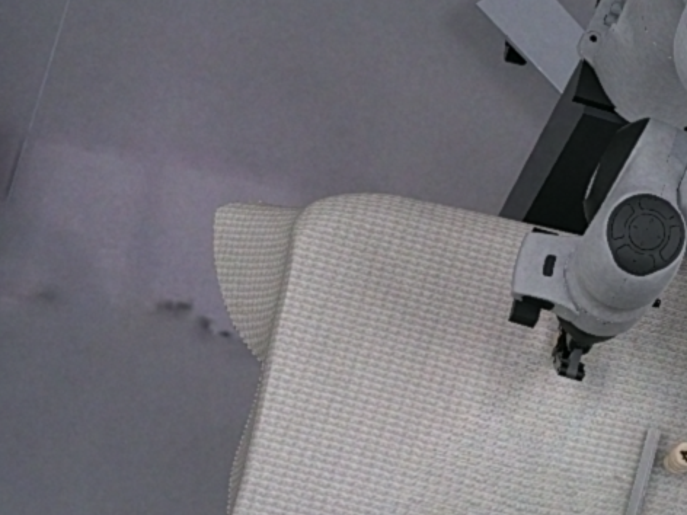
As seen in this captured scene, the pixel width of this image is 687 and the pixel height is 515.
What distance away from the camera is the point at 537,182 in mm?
2396

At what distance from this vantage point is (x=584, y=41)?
2123mm

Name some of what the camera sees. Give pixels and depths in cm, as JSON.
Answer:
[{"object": "grey stick", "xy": [641, 490], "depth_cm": 197.9}]

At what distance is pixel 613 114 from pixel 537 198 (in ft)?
0.889

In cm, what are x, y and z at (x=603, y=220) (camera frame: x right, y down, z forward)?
(22.5, -3.2, 170.7)

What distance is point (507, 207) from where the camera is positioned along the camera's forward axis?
8.945 ft

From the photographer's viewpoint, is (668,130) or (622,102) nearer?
(668,130)

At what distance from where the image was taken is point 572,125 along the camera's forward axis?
2.185m

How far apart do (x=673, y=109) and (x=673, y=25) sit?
163 mm

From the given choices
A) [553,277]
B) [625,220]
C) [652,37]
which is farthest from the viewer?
[652,37]

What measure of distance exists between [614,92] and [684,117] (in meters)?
0.079

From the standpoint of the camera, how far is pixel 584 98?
210.6 cm

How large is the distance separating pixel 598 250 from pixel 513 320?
0.179 m

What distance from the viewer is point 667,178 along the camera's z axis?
1731 mm

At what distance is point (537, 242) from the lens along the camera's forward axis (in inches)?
72.59

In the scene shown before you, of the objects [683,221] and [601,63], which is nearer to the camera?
[683,221]

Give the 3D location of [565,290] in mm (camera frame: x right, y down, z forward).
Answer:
(205, 30, 1819)

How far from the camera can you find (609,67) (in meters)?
2.088
